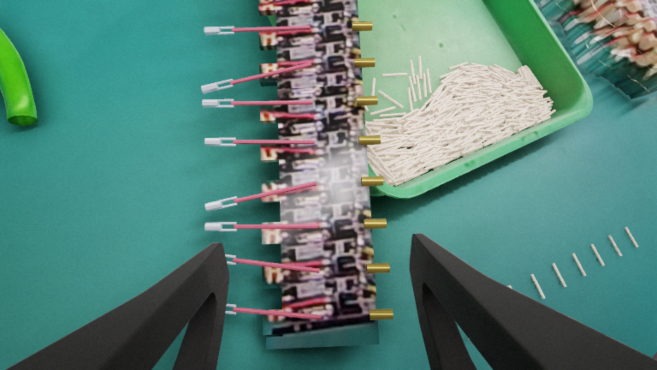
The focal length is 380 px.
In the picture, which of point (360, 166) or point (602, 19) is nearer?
point (360, 166)

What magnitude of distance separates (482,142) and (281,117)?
11.3cm

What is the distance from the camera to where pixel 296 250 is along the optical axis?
13.9 centimetres

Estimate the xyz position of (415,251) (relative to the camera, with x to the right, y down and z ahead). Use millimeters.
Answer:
(25, 19, 109)

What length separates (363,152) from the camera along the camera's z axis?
14.6cm

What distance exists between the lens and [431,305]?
0.333 feet

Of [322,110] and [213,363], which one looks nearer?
[213,363]

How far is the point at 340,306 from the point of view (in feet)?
0.445

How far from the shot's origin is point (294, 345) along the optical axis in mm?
134

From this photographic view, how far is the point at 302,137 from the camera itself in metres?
0.147

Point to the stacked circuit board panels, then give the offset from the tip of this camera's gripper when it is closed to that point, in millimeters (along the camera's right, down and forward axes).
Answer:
(583,50), offset (175, -111, 139)

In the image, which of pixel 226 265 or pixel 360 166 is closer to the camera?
pixel 226 265

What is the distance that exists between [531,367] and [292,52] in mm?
135

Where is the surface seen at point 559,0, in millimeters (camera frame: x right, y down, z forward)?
(157, -125, 256)

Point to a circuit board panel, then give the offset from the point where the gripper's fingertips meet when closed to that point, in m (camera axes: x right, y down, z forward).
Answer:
(316,169), offset (-0.002, -0.027, 0.029)

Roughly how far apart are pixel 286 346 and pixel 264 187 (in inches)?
2.26

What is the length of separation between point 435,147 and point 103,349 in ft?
0.519

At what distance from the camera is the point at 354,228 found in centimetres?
14.1

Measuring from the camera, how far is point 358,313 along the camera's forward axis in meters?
0.135
